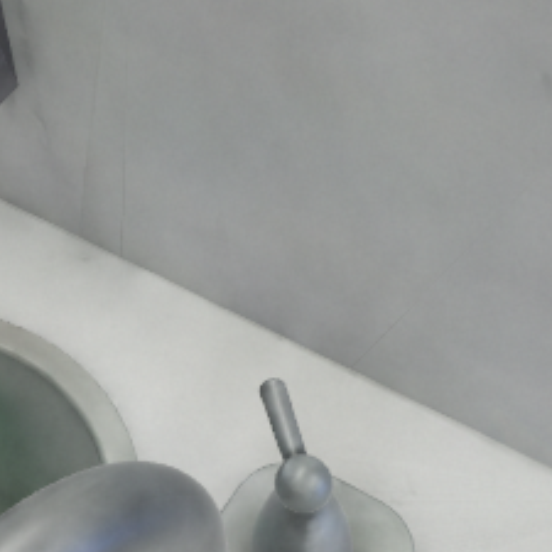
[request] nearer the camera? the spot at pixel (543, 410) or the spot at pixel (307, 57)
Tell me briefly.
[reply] Going with the spot at pixel (307, 57).
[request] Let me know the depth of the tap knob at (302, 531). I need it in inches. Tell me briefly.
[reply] Looks like 13.4 in.
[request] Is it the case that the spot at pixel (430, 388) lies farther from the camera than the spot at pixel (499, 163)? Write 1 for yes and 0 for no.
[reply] 1
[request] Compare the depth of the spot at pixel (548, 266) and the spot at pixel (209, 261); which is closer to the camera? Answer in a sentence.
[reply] The closer one is the spot at pixel (548, 266).
